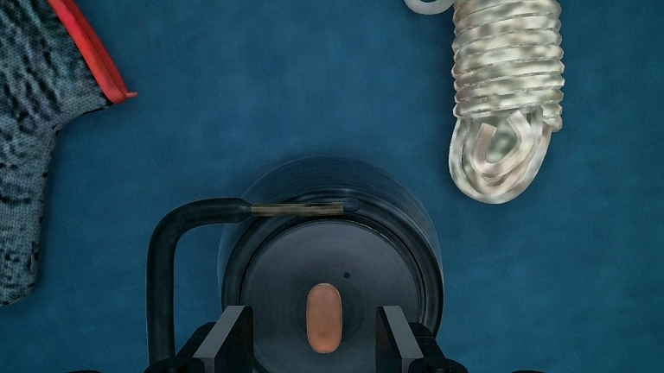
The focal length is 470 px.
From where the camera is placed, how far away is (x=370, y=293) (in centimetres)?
15.7

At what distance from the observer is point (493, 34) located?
6.88 inches

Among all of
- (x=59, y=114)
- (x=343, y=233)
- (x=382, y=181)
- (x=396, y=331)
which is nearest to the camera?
(x=396, y=331)

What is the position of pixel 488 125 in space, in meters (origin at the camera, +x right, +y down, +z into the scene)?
(0.060, -0.023, 0.179)

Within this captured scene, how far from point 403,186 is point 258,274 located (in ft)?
0.233

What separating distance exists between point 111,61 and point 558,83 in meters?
0.187

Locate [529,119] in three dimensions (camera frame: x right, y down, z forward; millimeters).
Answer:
(76, -26, 181)

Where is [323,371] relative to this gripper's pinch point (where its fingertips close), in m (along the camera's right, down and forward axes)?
(0.003, 0.017, 0.023)

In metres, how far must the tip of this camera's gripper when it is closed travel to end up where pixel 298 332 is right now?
0.023

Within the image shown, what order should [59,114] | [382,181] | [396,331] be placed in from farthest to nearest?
[59,114]
[382,181]
[396,331]

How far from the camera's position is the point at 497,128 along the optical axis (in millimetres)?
184

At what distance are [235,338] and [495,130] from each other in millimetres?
124

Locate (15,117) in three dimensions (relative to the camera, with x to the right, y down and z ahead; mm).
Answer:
(-136, -30, 201)

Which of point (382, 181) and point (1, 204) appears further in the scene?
point (1, 204)

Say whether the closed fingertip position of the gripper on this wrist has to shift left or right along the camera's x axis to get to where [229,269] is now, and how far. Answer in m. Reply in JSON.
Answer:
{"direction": "left", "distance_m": 0.030}

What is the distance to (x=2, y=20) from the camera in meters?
0.198

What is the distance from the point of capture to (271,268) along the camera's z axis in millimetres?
157

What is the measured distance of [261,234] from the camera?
0.161 meters

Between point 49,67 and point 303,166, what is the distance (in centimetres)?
11.8

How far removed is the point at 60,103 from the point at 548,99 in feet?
0.659

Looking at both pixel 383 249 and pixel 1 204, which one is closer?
pixel 383 249

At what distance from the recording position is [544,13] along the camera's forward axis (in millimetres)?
172

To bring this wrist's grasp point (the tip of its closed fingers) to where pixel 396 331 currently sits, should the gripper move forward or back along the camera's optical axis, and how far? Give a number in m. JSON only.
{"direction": "back", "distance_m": 0.018}

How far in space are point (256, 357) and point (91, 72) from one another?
5.52 inches

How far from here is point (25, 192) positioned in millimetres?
206

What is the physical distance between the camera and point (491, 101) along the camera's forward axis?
177 mm

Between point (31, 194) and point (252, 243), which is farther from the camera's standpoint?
point (31, 194)
